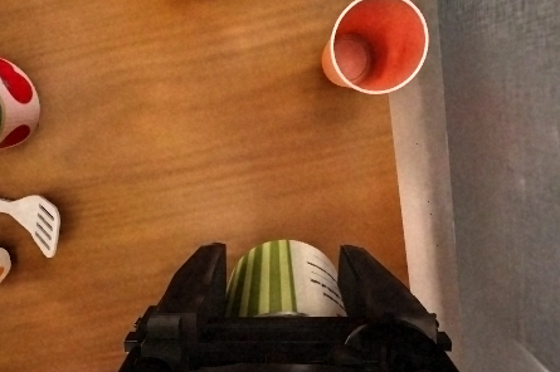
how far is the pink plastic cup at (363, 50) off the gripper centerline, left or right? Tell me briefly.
That's 52 millimetres to the right.
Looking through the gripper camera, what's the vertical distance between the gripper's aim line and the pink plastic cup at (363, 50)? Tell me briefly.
I'd say 109 millimetres up.
